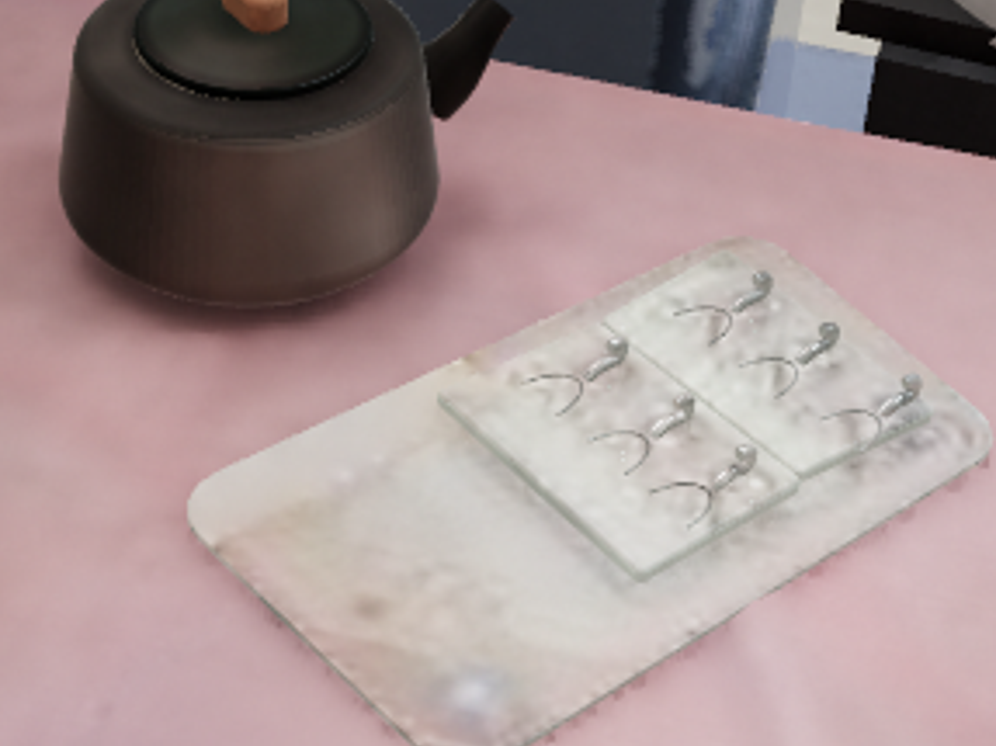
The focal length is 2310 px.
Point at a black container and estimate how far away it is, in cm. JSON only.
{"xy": [314, 234], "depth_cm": 57.5}
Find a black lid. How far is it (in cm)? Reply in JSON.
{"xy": [230, 8], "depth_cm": 58.3}
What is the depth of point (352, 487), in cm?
53.8
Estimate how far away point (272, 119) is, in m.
0.564
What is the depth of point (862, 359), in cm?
59.0
